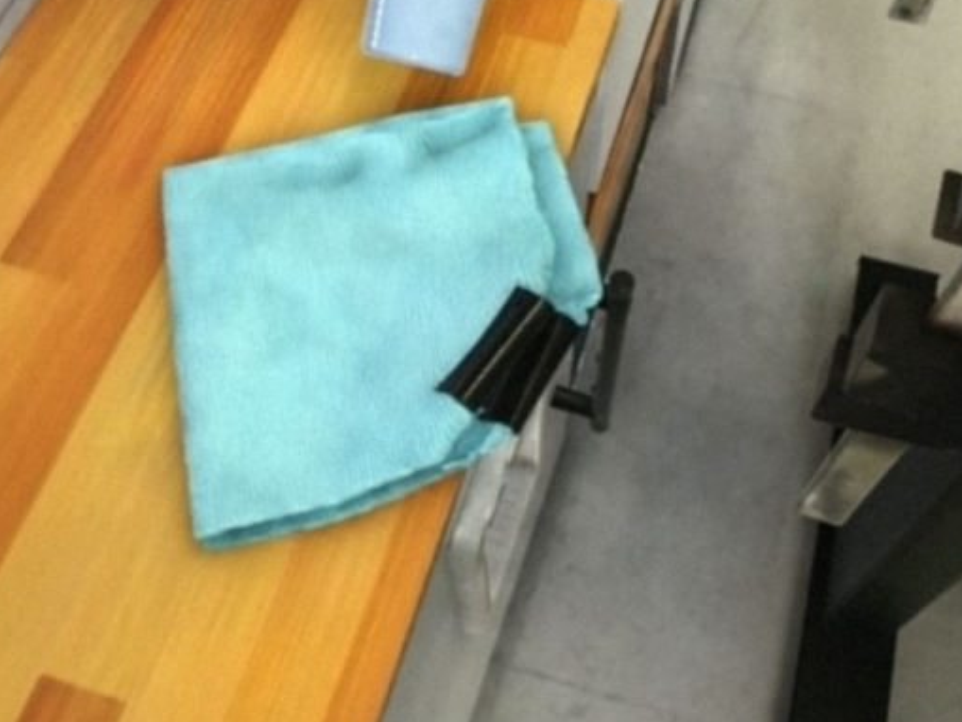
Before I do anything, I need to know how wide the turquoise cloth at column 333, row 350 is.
156 mm.
